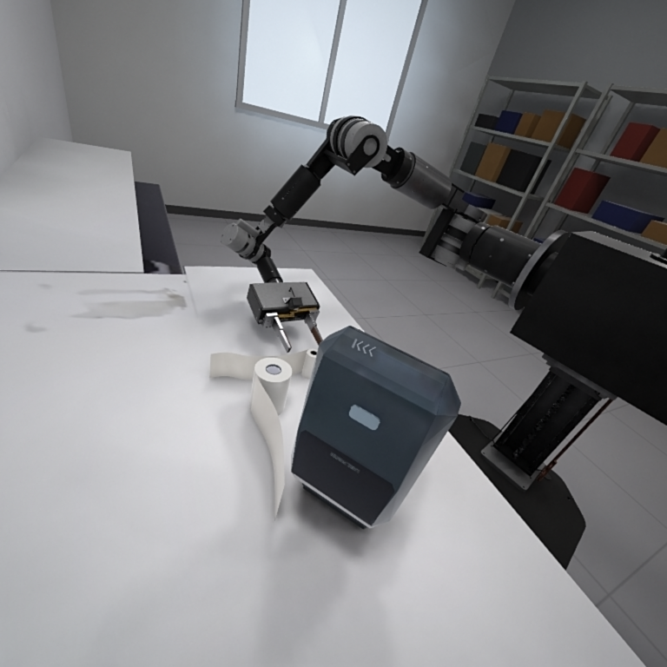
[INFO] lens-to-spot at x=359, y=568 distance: 43.0 cm
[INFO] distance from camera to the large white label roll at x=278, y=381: 54.9 cm
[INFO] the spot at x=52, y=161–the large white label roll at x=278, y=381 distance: 165.2 cm
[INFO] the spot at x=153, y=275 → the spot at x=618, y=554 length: 196.8 cm
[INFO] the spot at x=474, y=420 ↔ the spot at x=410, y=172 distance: 98.7 cm
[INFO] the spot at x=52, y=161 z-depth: 146.1 cm
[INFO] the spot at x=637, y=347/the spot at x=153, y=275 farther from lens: the spot at x=153, y=275
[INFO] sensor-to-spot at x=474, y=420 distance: 134.6 cm
